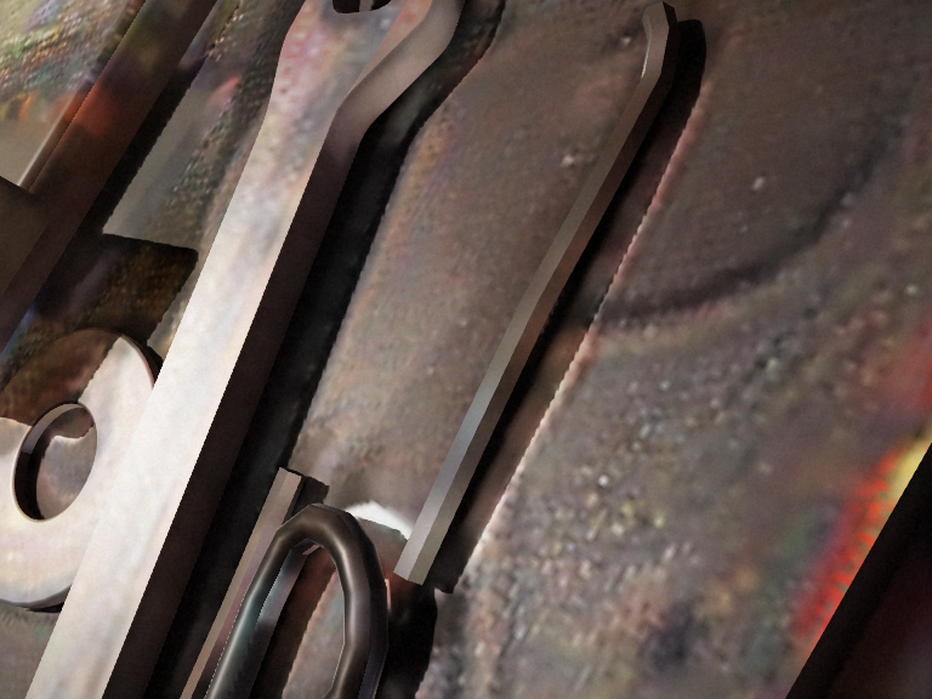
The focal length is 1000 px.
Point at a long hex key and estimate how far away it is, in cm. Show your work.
Pixel: (443, 492)
Edge pixels: (418, 583), (674, 11)
Size in the image = √((674 − 418)² + (583 − 11)²) = 627 px
Real size ≈ 13.4 cm
Distance = focal length × real size ÷ size in the image = 1000 × 13.4 ÷ 627 = 21.4 cm
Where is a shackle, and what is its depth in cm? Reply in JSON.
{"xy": [356, 578], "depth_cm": 20.3}
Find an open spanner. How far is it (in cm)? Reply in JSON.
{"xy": [318, 70], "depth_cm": 25.8}
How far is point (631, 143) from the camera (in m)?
0.212
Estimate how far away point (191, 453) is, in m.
0.235
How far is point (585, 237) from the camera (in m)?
0.210
